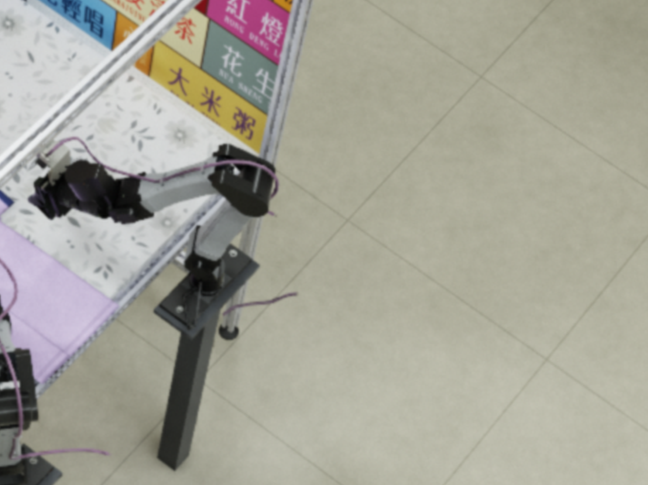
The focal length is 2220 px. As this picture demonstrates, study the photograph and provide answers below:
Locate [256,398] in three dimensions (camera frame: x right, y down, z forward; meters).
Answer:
(-0.159, 0.365, 5.195)

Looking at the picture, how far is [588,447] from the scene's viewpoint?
525.8cm

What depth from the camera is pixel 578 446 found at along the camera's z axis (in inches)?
206.94

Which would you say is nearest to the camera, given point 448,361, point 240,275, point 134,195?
point 134,195

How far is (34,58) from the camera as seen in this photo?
4699 mm

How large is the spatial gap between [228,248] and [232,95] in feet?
1.133

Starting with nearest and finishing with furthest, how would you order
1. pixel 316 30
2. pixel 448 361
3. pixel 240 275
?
1. pixel 240 275
2. pixel 448 361
3. pixel 316 30

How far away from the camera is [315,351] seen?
5.287m

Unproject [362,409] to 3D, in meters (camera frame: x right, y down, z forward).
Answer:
(0.089, 0.393, 5.222)

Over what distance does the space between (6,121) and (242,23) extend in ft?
1.823

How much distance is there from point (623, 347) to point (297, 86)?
107.0cm

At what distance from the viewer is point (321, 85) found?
5.718 metres

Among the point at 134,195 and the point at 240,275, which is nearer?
the point at 134,195

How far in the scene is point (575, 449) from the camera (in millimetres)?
5251

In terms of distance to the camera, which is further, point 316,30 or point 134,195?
point 316,30

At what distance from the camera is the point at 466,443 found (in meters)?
5.215

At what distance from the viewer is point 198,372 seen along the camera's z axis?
15.417 feet

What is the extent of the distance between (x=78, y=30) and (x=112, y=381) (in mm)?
858

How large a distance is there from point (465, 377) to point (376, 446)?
29.8 centimetres

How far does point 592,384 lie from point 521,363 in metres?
0.176

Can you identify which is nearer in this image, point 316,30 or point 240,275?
point 240,275

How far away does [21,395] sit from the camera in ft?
12.482

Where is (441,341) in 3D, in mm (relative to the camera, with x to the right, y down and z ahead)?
(282, 240, 5355)
